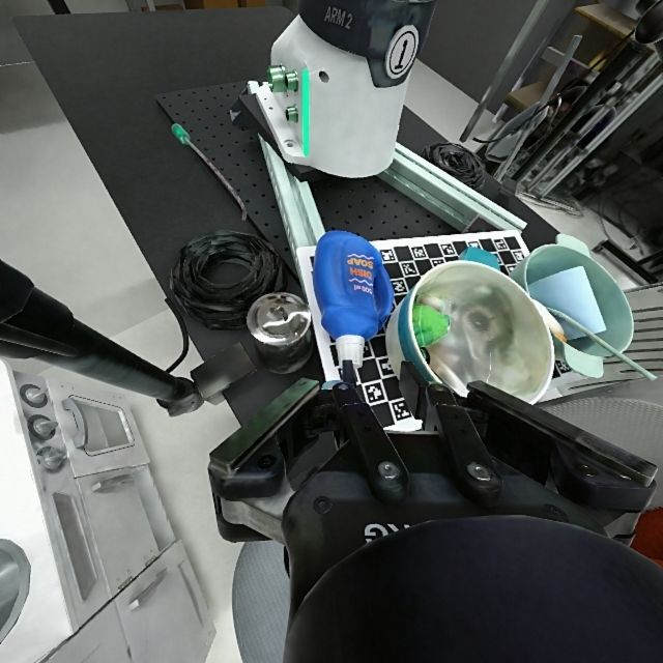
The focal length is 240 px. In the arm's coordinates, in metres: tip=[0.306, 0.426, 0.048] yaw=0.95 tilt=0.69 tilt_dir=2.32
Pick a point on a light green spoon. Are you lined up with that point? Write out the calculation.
Light green spoon: at (632, 364)
Spot straight below the gripper: (358, 385)
Error right in the image ≈ 0.214 m
Error up in the image ≈ 0.018 m
Image right, in the arm's axes = (cos(yaw), sin(yaw)) = (cos(0.95), sin(0.95)) = (0.582, 0.813)
Image up, in the arm's axes = (-sin(yaw), cos(yaw)) = (-0.813, 0.582)
Move = error right * image right + error up * image up = 0.214 * (0.582, 0.813) + 0.018 * (-0.813, 0.582) = (0.110, 0.184) m
Goal = tip + move = (0.306, 0.426) + (0.110, 0.184) = (0.416, 0.610) m
Distance to move = sqrt(0.110^2 + 0.184^2) = 0.214 m
Lined up (within 0.02 m)? 0.214 >= 0.02, so no
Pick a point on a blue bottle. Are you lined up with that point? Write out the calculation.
Blue bottle: at (338, 271)
Spot straight below the gripper: (358, 385)
Error right in the image ≈ -0.028 m
Error up in the image ≈ 0.088 m
Image right, in the arm's axes = (cos(yaw), sin(yaw)) = (cos(0.95), sin(0.95)) = (0.582, 0.813)
Image up, in the arm's axes = (-sin(yaw), cos(yaw)) = (-0.813, 0.582)
Move = error right * image right + error up * image up = -0.028 * (0.582, 0.813) + 0.088 * (-0.813, 0.582) = (-0.088, 0.028) m
Goal = tip + move = (0.306, 0.426) + (-0.088, 0.028) = (0.218, 0.454) m
Distance to move = sqrt((-0.088)^2 + 0.028^2) = 0.092 m
Lined up (within 0.02 m)? 0.092 >= 0.02, so no
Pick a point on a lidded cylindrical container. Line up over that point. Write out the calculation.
Lidded cylindrical container: at (264, 321)
Spot straight below the gripper: (358, 385)
Error right in the image ≈ -0.087 m
Error up in the image ≈ 0.049 m
Image right, in the arm's axes = (cos(yaw), sin(yaw)) = (cos(0.95), sin(0.95)) = (0.582, 0.813)
Image up, in the arm's axes = (-sin(yaw), cos(yaw)) = (-0.813, 0.582)
Move = error right * image right + error up * image up = -0.087 * (0.582, 0.813) + 0.049 * (-0.813, 0.582) = (-0.090, -0.042) m
Goal = tip + move = (0.306, 0.426) + (-0.090, -0.042) = (0.216, 0.384) m
Distance to move = sqrt((-0.090)^2 + (-0.042)^2) = 0.099 m
Lined up to begin with (within 0.02 m)? 0.099 >= 0.02, so no
